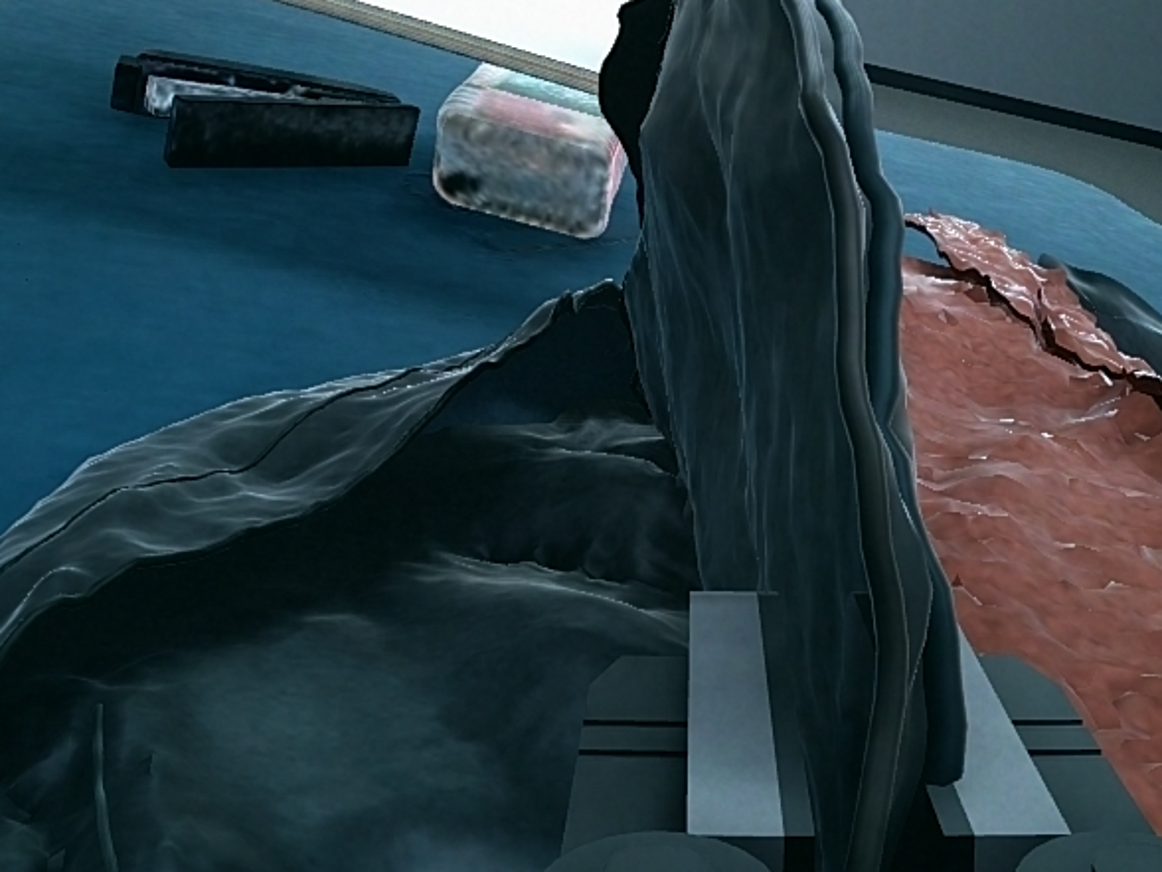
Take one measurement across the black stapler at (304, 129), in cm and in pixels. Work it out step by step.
Actual span ≈ 12.0 cm
Endpoints: (110, 100), (412, 145)
Apparent span = sqrt((412 - 110)^2 + (145 - 100)^2) = 305 px
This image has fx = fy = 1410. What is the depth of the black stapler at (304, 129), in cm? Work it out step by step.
Distance = focal length * actual span / apparent span = 1410 * 12.0 / 305 = 55.5 cm
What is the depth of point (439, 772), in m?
0.234
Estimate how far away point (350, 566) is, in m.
0.305
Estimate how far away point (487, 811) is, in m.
0.229
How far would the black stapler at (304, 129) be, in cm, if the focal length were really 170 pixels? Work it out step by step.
Distance = focal length * actual span / apparent span = 170 * 12.0 / 305 = 6.7 cm
